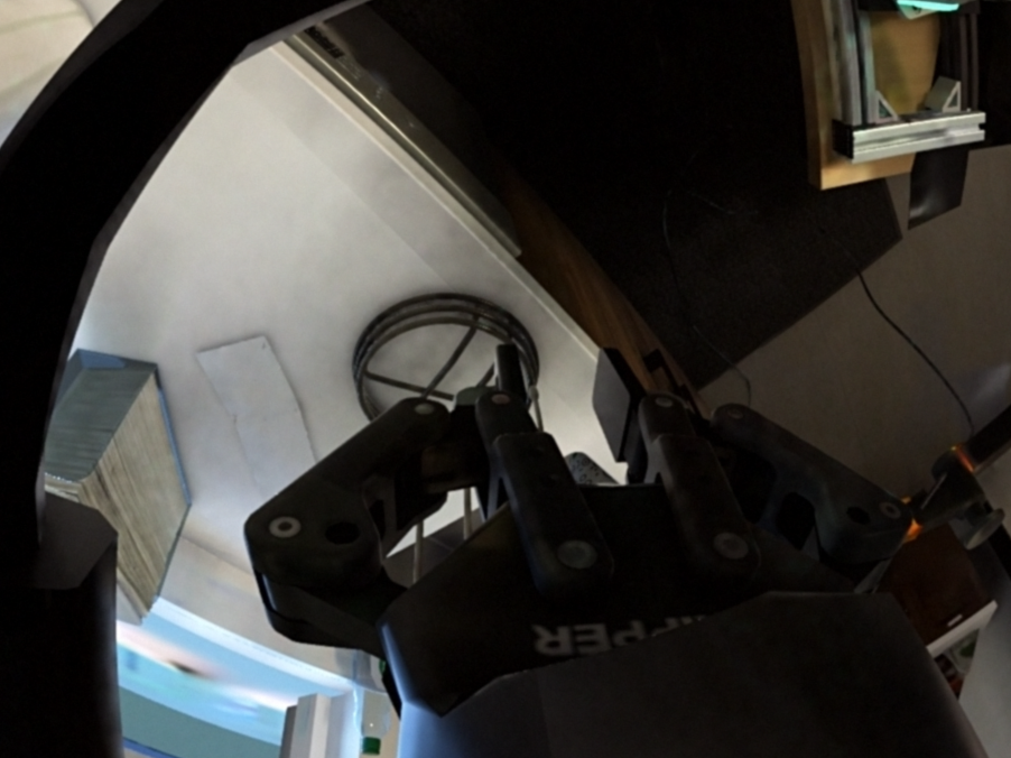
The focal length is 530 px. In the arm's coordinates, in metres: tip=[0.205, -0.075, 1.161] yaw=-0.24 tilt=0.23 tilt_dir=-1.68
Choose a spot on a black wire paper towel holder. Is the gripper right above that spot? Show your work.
Black wire paper towel holder: pixel (358, 363)
Going straight down, the gripper lands at: (466, 68)
Gap right in the picture ≈ -0.113 m
Gap up in the picture ≈ -0.167 m
Picture right, in the arm's axes = (cos(yaw), sin(yaw)) = (cos(-0.24), sin(-0.24)) = (0.971, -0.238)
Picture up, in the arm's axes = (-sin(yaw), cos(yaw)) = (0.238, 0.971)
Move = gap right × picture right + gap up × picture up = -0.113 × (0.971, -0.238) + (-0.167) × (0.238, 0.971) = (-0.149, -0.135) m
New position = tip + move = (0.205, -0.075) + (-0.149, -0.135) = (0.056, -0.210) m
Distance to move = √((-0.149)² + (-0.135)²) = 0.201 m
Lined up (within 0.02 m)? 0.201 ≥ 0.02, so no
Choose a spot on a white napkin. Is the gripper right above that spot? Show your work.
White napkin: pixel (279, 453)
Going straight down, the gripper lands at: (466, 68)
Gap right in the picture ≈ -0.216 m
Gap up in the picture ≈ -0.303 m
Picture right, in the arm's axes = (cos(yaw), sin(yaw)) = (cos(-0.24), sin(-0.24)) = (0.971, -0.238)
Picture up, in the arm's axes = (-sin(yaw), cos(yaw)) = (0.238, 0.971)
Move = gap right × picture right + gap up × picture up = -0.216 × (0.971, -0.238) + (-0.303) × (0.238, 0.971) = (-0.282, -0.243) m
New position = tip + move = (0.205, -0.075) + (-0.282, -0.243) = (-0.077, -0.318) m
Distance to move = √((-0.282)² + (-0.243)²) = 0.372 m
Lined up (within 0.02 m)? 0.372 ≥ 0.02, so no
